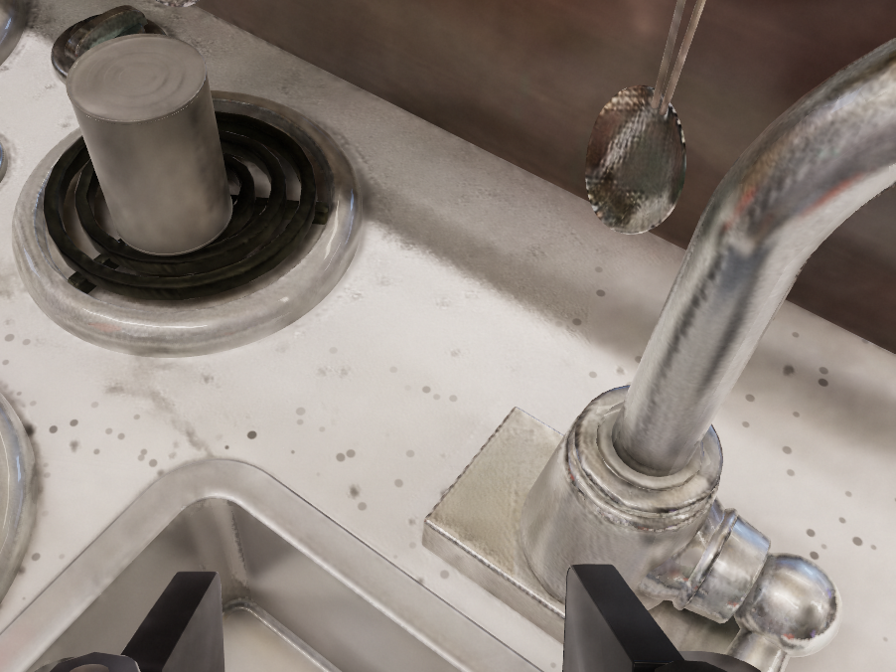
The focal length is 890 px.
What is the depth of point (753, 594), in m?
0.215
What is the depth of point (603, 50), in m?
0.307
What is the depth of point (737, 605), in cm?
21.5
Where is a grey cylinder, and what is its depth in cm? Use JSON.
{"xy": [144, 174], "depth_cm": 28.3}
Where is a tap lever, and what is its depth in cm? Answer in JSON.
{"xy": [761, 588], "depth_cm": 21.4}
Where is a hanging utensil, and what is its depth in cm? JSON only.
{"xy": [619, 167], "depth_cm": 26.1}
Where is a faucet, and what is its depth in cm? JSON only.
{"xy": [811, 179], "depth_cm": 13.0}
